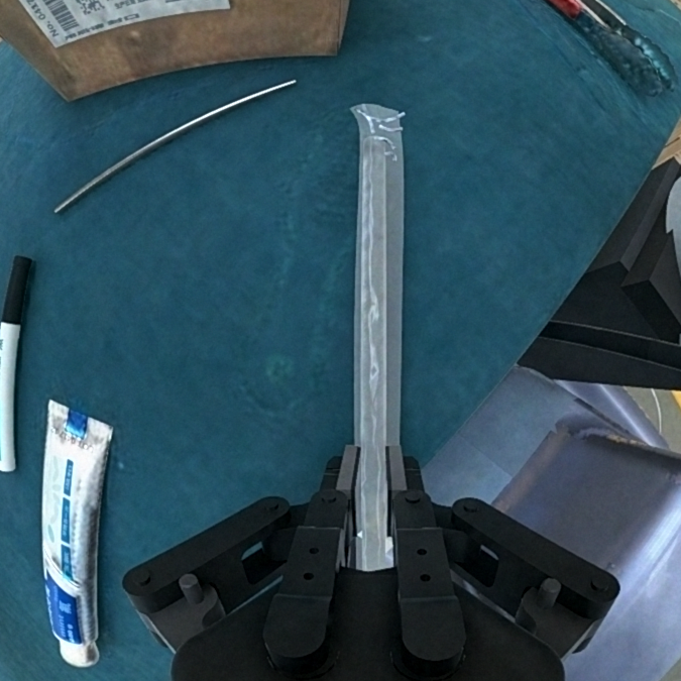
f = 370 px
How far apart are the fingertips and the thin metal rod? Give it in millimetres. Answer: 229
